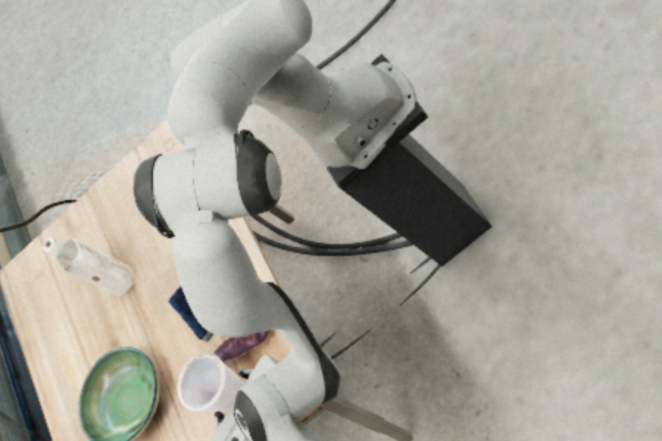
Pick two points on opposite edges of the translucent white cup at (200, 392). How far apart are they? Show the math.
True span ~ 10.7 cm
Edge pixels: (185, 408), (227, 366)
Span in the image = sqrt((227 - 185)**2 + (408 - 366)**2) = 59 px
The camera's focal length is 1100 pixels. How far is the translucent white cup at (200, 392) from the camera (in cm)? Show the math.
Distance = focal length * true span / span in the image = 1100 * 10.7 / 59 = 199.5 cm
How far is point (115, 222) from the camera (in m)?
2.36
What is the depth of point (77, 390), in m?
2.28
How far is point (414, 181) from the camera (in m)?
2.15
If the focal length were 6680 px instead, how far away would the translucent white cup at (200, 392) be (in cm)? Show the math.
Distance = focal length * true span / span in the image = 6680 * 10.7 / 59 = 1211.5 cm
